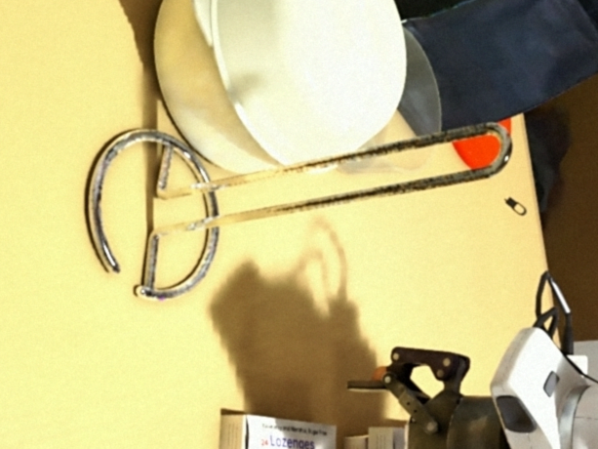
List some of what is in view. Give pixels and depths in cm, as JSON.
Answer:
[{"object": "white round container", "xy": [323, 83], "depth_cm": 81.5}, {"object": "silver paper towel holder", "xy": [206, 265], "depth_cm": 88.3}]

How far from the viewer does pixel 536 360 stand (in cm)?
72.7

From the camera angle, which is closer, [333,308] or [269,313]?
[269,313]

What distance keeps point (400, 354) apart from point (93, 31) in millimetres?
346

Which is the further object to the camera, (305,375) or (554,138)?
(554,138)

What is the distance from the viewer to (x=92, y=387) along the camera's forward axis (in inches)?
30.91

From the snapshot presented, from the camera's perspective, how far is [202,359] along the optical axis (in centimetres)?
87.7

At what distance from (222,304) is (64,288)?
165 millimetres

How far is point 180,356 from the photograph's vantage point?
0.859 metres

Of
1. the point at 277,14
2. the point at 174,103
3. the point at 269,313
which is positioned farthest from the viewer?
the point at 269,313

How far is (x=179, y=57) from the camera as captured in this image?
2.797 feet

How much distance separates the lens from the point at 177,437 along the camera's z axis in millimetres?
843

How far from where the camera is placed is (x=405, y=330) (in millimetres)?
1116

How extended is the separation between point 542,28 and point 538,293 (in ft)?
1.052

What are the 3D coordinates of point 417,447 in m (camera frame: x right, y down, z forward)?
(0.091, 0.172, 0.820)

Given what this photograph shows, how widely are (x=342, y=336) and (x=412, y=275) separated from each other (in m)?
0.145

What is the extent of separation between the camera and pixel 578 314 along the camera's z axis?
2112 mm

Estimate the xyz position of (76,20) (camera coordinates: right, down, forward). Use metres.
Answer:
(-0.168, -0.154, 0.822)
